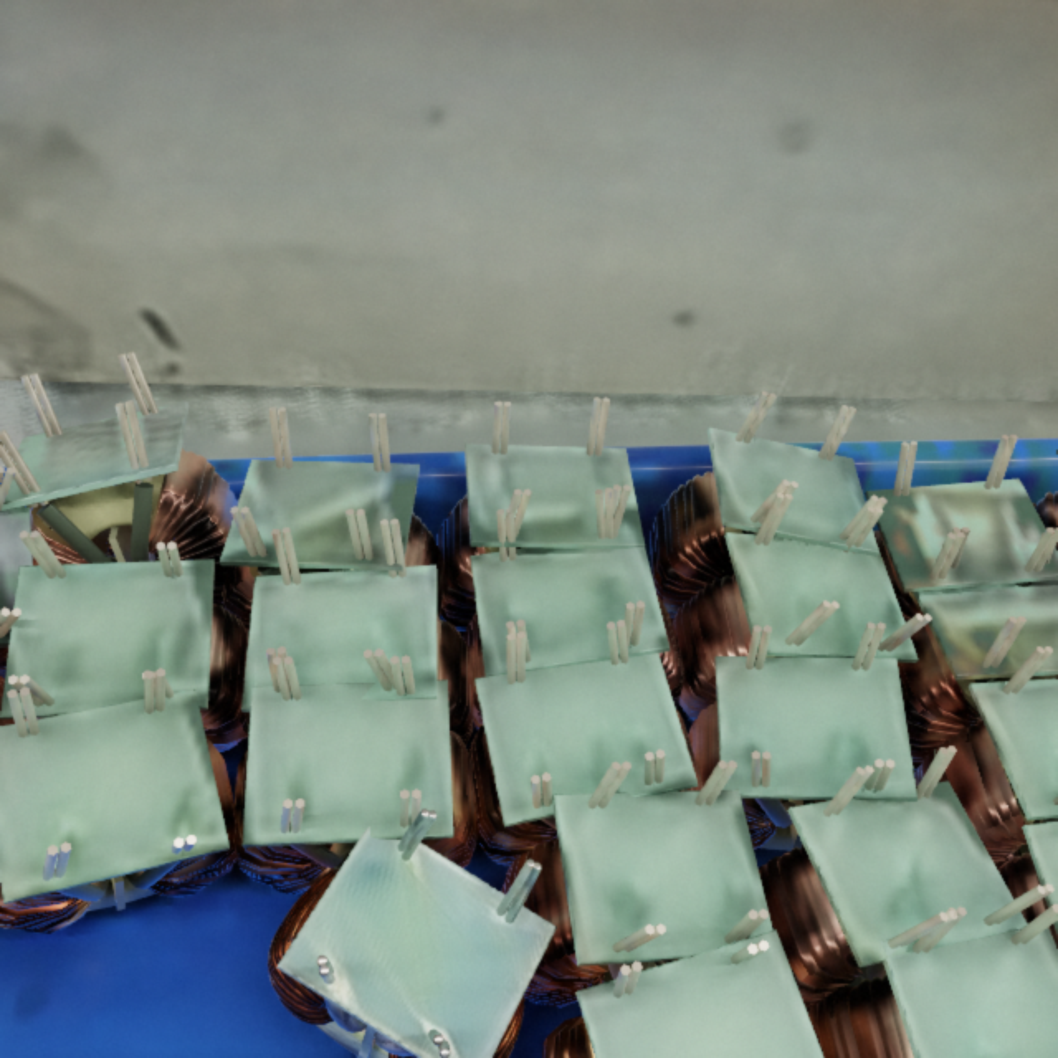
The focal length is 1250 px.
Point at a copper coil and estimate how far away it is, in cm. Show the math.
Position in the image: (440, 969)
Opposite edges: (307, 889), (523, 997)
Size in the image = √((523 - 307)² + (997 - 889)²) = 241 px
Real size ≈ 4.0 cm
Depth = focal length · real size / size in the image = 1250 · 4.0 / 241 = 20.7 cm
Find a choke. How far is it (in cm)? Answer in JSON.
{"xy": [154, 772], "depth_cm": 20.3}
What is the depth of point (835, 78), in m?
0.26
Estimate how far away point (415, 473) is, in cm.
24.6
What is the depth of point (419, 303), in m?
0.30
